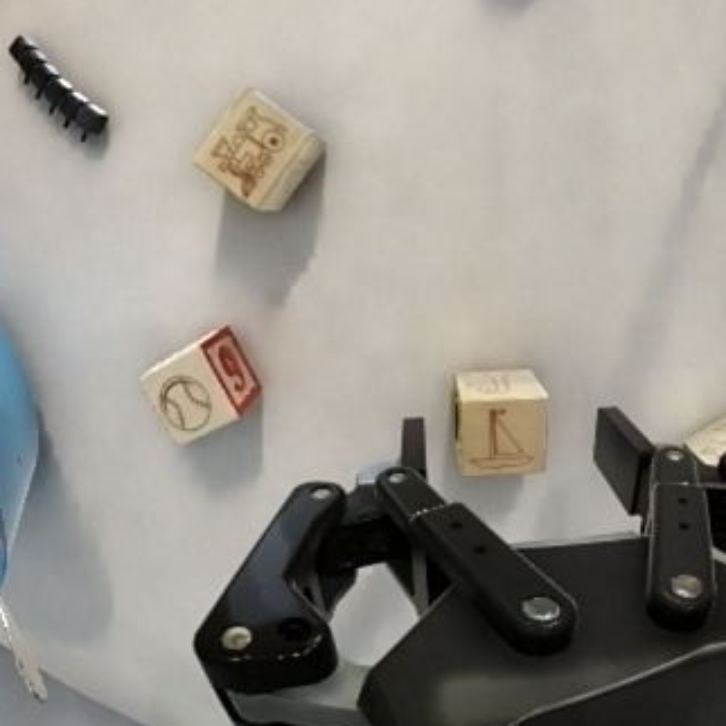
Depth reading at the train picture letter block near (246, 165)? I need it in metres. Digits only.

0.148

How far is point (434, 542) from where the picture was taken? I need it in metres. Digits only.

0.089

what is distance of point (328, 645) to the camera
I need it in metres. Digits only.

0.072

Determine whether the spoon near (37, 695) is positioned at a distance of less than 0.3 metres from the camera. Write 1 for yes and 0 for no.

1

Compute the depth of point (420, 612) in camera coordinates. I need it in metres. Digits only.

0.106

How much farther into the scene does point (346, 630) lie than point (488, 271)? I need it in metres. Digits only.

0.061

Distance of point (657, 314) from the lens? I need it in metres. Digits only.

0.176

